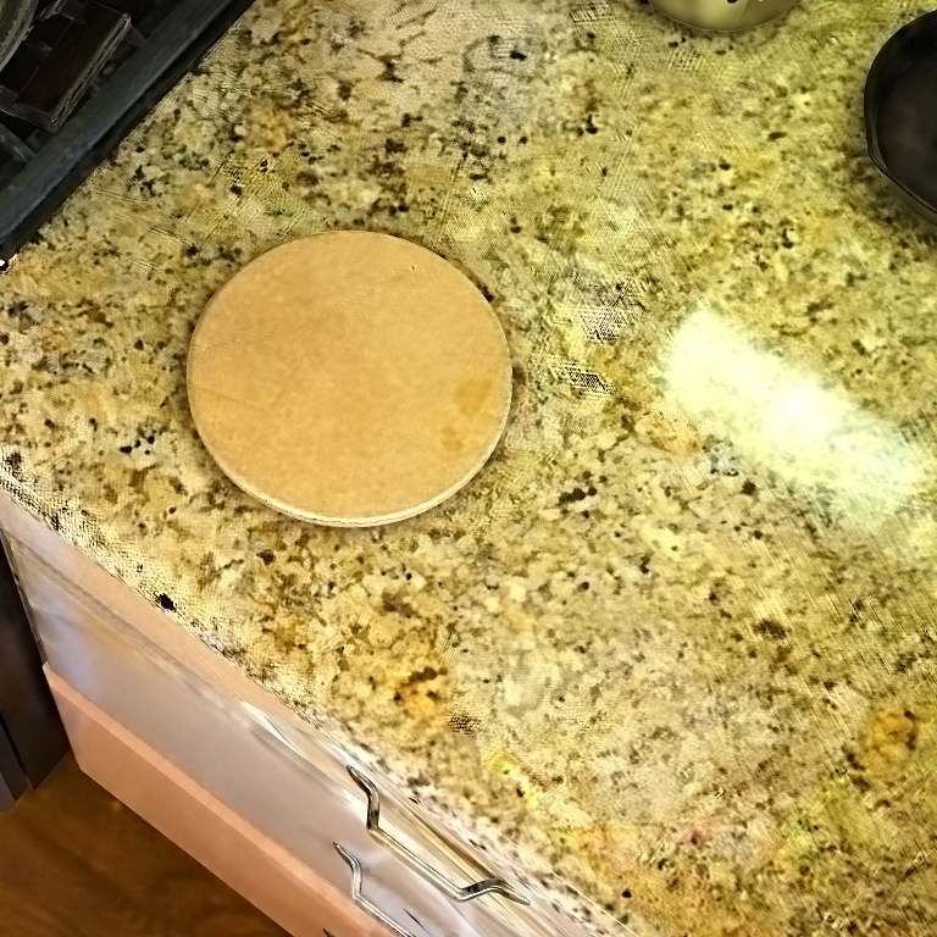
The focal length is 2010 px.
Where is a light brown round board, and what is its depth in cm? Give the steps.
Position in the image: (375, 409)
Opposite edges: (186, 378), (512, 378)
Span in the image = 512 - 186 = 326 px
True span ≈ 18.0 cm
Depth = focal length * true span / span in the image = 2010 * 18.0 / 326 = 111.0 cm
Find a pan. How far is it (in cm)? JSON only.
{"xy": [103, 38], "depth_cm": 105.4}
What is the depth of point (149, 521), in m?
1.089
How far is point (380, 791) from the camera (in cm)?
114.7
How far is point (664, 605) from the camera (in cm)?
107.6
